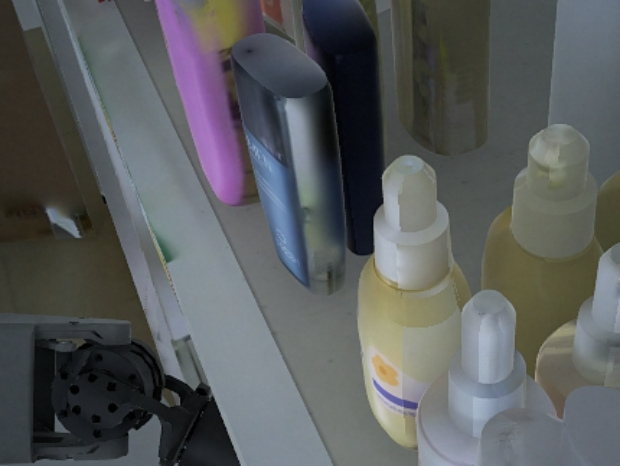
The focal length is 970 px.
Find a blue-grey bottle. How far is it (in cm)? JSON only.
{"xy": [284, 156], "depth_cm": 36.8}
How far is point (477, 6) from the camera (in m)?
0.428
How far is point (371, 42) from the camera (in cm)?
36.5
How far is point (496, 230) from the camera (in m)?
0.355
